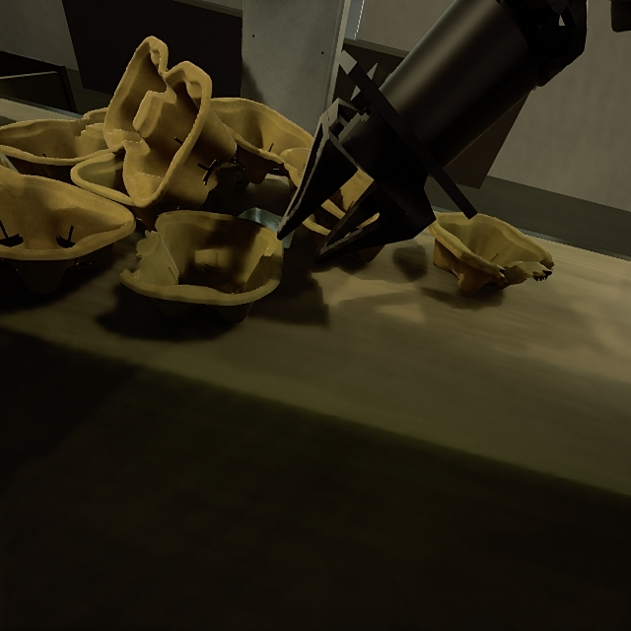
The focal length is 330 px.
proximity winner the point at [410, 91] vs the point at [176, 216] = the point at [410, 91]
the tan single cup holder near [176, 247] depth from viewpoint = 0.267 metres
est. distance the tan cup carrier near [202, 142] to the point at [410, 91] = 0.150 metres
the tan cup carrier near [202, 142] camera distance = 0.236 metres
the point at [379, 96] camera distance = 0.148 metres
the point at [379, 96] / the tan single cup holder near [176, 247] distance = 0.190 metres
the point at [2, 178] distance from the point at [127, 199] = 0.090 metres
